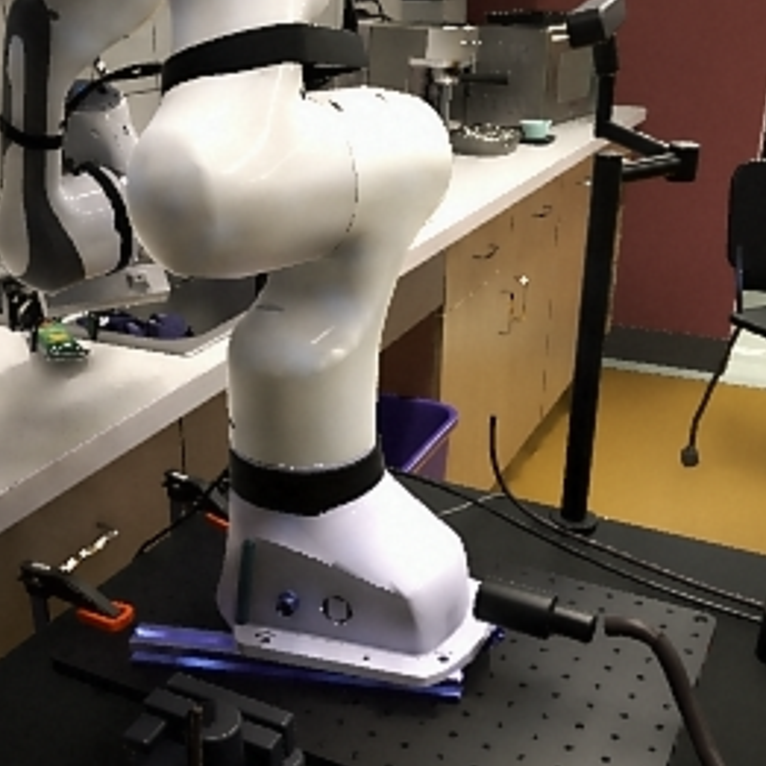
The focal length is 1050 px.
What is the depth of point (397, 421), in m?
2.13
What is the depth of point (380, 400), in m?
2.13
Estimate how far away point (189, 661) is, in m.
0.80
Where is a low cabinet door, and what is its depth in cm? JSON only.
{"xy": [515, 424], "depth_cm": 274.3}
